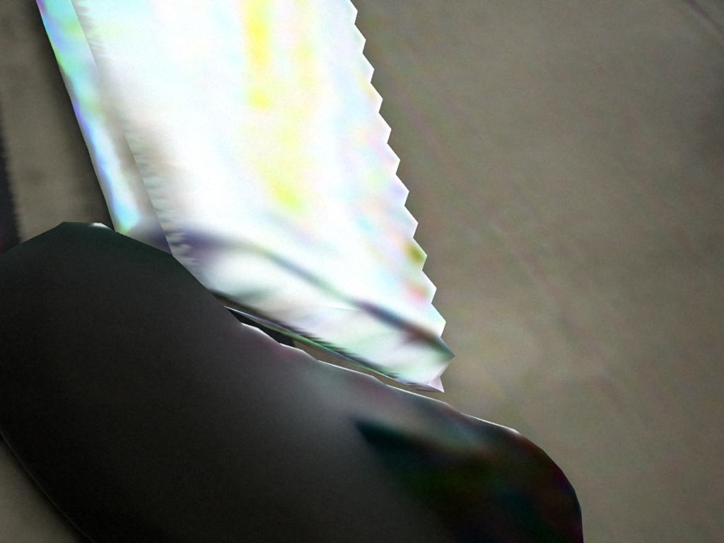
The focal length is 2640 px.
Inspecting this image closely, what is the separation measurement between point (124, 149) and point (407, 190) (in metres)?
0.066

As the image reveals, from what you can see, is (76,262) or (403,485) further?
(76,262)

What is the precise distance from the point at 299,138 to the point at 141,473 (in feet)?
0.346

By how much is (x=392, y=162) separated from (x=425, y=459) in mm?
99

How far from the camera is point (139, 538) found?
0.535 metres

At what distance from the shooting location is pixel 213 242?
581mm

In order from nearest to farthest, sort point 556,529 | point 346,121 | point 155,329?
point 556,529
point 155,329
point 346,121

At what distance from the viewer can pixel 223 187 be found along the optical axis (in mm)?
590

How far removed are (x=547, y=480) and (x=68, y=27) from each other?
0.187 m

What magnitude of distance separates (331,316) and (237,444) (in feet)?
0.157

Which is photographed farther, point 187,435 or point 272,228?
point 272,228

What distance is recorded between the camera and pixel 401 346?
0.566 m

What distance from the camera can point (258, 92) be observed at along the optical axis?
0.617 m

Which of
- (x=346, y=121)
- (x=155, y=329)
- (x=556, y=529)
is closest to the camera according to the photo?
(x=556, y=529)

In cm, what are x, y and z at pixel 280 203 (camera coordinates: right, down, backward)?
(-1.8, -1.5, -58.9)

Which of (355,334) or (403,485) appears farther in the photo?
(355,334)

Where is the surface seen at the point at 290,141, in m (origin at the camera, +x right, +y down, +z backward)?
(-0.016, -0.030, -0.606)

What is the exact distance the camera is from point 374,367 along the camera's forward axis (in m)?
0.568

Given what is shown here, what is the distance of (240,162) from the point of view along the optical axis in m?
0.597

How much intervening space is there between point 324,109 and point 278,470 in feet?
0.387

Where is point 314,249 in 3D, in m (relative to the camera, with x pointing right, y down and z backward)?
(-0.010, -0.005, -0.580)

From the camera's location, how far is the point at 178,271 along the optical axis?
1.854 ft

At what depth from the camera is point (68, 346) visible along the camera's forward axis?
559 millimetres
